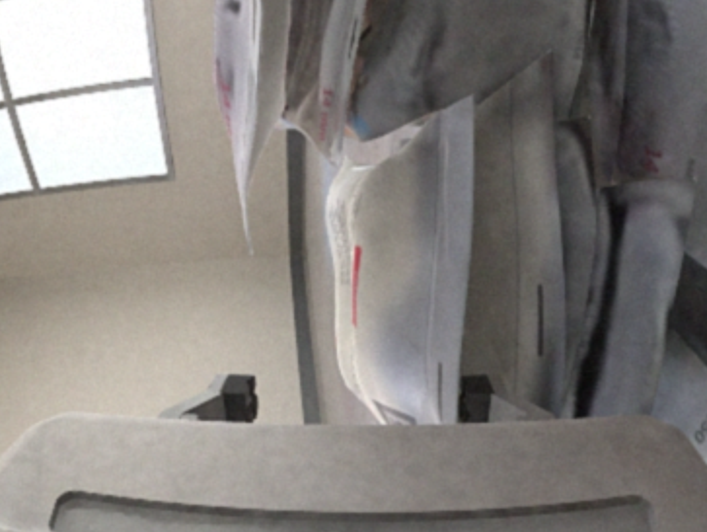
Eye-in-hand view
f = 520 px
[INFO] more distant of pixel column 645, row 453 / pixel column 378, row 314: pixel column 378, row 314
[INFO] est. distance pixel column 581, row 314 to pixel column 378, row 314 (centimetres): 8.9
[INFO] pixel column 651, row 176 depth estimate (centimetres): 21.9
[INFO] pixel column 645, row 453 / pixel column 608, row 43 distance (centimetres): 17.8
[INFO] estimated depth of pixel column 581, row 314 (centimetres): 17.2
[INFO] pixel column 528, row 250 depth estimate (centimetres): 18.0
[INFO] pixel column 608, row 43 camera distance (centimetres): 20.1
[INFO] pixel column 528, row 250 to pixel column 676, row 156 dist (centimetres): 10.0
